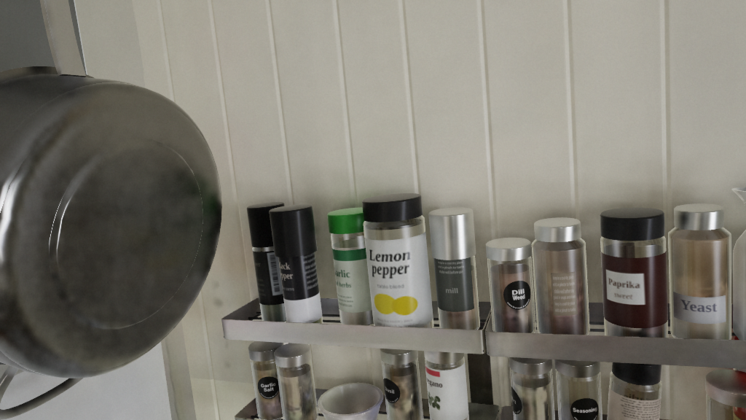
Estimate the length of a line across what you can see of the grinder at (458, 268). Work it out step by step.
Real size ≈ 4.2 cm
Edges: (434, 270), (475, 267)
Apparent size = √((475 - 434)² + (270 - 267)²) = 41 px
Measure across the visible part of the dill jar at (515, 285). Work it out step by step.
Real size ≈ 4.2 cm
Edges: (489, 287), (533, 284)
Apparent size = √((533 - 489)² + (287 - 284)²) = 44 px
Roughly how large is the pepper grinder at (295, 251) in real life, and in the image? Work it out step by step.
Real size ≈ 13.2 cm
Edges: (290, 205), (304, 322)
Apparent size = √((304 - 290)² + (322 - 205)²) = 118 px
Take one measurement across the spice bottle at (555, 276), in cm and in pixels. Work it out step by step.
Real size ≈ 4.8 cm
Edges: (534, 278), (587, 275)
Apparent size = √((587 - 534)² + (278 - 275)²) = 53 px
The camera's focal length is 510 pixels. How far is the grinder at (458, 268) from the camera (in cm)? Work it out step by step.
Depth = focal length × real size / apparent size = 510 × 4.2 / 41 = 52.2 cm
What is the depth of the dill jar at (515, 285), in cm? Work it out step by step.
Depth = focal length × real size / apparent size = 510 × 4.2 / 44 = 48.7 cm
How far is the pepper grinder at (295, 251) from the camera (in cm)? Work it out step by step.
Depth = focal length × real size / apparent size = 510 × 13.2 / 118 = 57.1 cm
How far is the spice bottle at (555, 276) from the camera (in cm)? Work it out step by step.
Depth = focal length × real size / apparent size = 510 × 4.8 / 53 = 46.2 cm
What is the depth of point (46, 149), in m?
0.323
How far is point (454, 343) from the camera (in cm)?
50.8
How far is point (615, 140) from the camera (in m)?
0.507
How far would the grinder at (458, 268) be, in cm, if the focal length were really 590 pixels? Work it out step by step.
Depth = focal length × real size / apparent size = 590 × 4.2 / 41 = 60.4 cm
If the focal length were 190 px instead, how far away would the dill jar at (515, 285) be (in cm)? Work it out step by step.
Depth = focal length × real size / apparent size = 190 × 4.2 / 44 = 18.1 cm
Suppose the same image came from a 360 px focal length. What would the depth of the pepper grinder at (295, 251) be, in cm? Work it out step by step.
Depth = focal length × real size / apparent size = 360 × 13.2 / 118 = 40.3 cm
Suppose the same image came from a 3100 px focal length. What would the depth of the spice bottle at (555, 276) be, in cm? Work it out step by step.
Depth = focal length × real size / apparent size = 3100 × 4.8 / 53 = 280.8 cm
